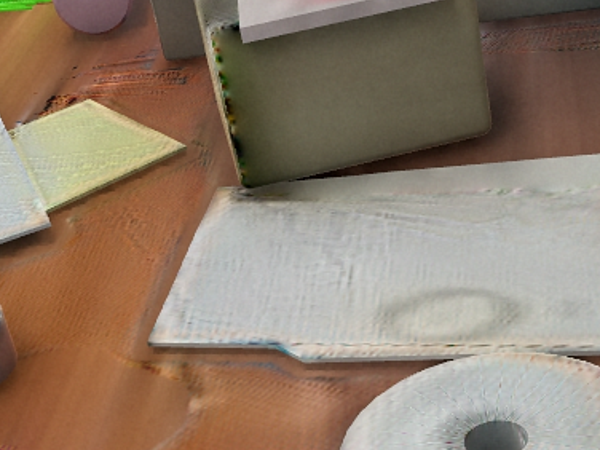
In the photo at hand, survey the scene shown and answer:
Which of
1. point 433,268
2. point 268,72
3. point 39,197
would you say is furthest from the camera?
point 39,197

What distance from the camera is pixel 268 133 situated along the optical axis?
37.3 centimetres

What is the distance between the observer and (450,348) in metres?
0.298

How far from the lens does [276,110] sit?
37.0cm

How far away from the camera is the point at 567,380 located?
10.47 inches

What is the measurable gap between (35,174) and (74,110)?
4.4 cm

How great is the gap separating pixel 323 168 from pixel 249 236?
34mm

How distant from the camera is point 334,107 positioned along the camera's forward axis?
372mm

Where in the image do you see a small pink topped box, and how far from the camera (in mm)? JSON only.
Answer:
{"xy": [364, 32], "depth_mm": 365}

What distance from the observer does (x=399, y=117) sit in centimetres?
37.6

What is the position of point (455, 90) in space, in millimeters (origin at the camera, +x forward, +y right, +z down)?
(375, 40, -35)

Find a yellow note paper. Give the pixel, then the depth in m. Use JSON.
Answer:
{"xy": [71, 160], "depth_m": 0.419}

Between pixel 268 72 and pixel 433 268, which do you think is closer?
pixel 433 268

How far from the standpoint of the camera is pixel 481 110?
379 mm

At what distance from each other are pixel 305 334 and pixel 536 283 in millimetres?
52

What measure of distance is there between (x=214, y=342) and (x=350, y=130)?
0.275 feet

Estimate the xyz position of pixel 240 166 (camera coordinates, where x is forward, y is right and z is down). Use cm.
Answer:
(37.6, -1.6, -1.5)

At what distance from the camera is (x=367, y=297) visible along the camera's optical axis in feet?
1.056
